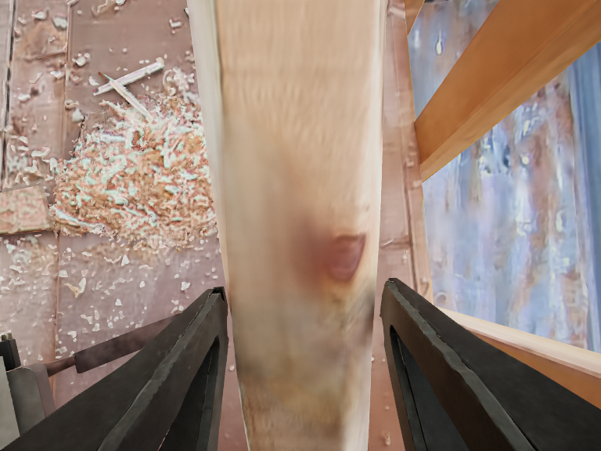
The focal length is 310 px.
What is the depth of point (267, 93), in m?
0.072
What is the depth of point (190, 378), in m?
0.066
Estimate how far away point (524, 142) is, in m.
0.768
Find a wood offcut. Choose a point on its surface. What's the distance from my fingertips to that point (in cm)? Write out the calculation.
Where the fingertips would meet: pixel (303, 298), depth ≈ 9.9 cm
Wood offcut: pixel (23, 210), depth ≈ 31.0 cm
Forward = object depth − fingertip depth = 31.0 − 9.9 = 21.1 cm
Right of the fingertips ≈ -27.5 cm
Down from the fingertips ≈ -3.8 cm
Total distance = √(forward² + right² + down²) = √(21.1² + (-27.5)² + (-3.8)²) = 34.9 cm
